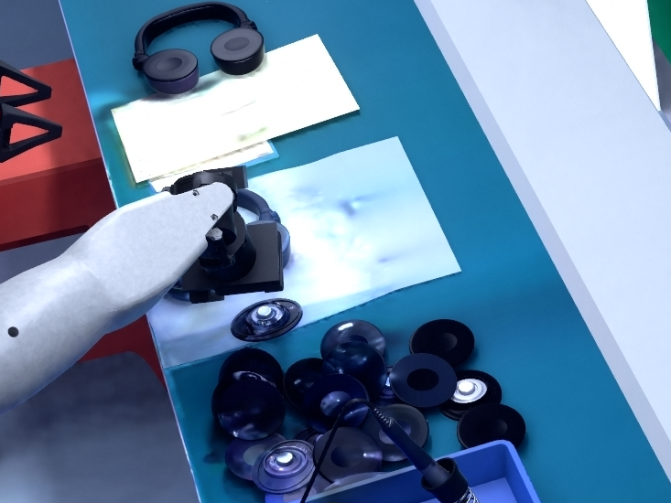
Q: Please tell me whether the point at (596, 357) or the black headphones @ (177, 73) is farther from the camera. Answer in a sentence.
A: Of the pair the point at (596, 357) and the black headphones @ (177, 73), the one farther out is the black headphones @ (177, 73).
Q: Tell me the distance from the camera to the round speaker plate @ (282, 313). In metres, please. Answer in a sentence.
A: The round speaker plate @ (282, 313) is at a depth of 2.71 m.
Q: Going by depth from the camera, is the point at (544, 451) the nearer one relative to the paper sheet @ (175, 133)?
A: yep
